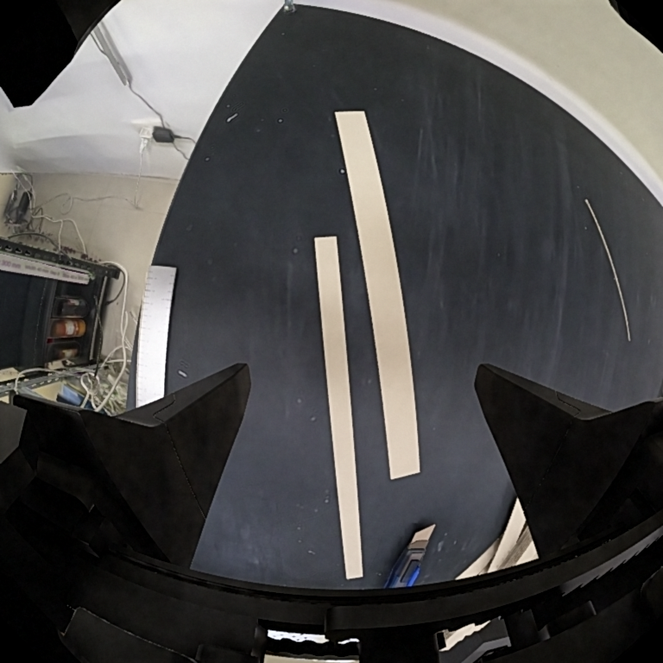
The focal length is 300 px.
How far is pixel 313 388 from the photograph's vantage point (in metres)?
0.225

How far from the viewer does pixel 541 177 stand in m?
0.241

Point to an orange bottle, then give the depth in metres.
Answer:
(79, 327), 0.821 metres

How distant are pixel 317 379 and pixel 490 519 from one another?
0.247 meters

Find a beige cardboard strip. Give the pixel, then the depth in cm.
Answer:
[396, 395], 23.0 cm

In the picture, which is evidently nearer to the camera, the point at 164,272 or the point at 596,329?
the point at 164,272

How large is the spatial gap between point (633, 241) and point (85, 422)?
543 millimetres

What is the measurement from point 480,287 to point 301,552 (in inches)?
11.46

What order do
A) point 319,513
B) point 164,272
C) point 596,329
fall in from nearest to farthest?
1. point 164,272
2. point 319,513
3. point 596,329

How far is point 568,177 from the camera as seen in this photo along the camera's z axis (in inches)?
9.65

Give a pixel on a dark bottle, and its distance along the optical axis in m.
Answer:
(61, 306), 0.704 m

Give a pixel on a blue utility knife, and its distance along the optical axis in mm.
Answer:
(417, 546), 227 mm

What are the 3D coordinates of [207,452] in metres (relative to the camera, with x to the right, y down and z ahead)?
(-0.035, 0.034, 0.075)

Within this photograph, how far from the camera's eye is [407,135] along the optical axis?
22.6 cm

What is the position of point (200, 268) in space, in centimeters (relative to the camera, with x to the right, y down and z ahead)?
(-10.1, -4.9, 21.4)

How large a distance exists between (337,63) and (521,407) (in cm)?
32.7

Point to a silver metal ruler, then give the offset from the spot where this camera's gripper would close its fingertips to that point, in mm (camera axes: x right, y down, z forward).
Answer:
(150, 355), offset (-156, 1, 100)

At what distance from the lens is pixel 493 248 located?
0.236 m

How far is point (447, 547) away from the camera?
244mm

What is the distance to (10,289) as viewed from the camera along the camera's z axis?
0.515 metres

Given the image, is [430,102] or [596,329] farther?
[596,329]

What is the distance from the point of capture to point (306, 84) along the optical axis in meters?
0.215
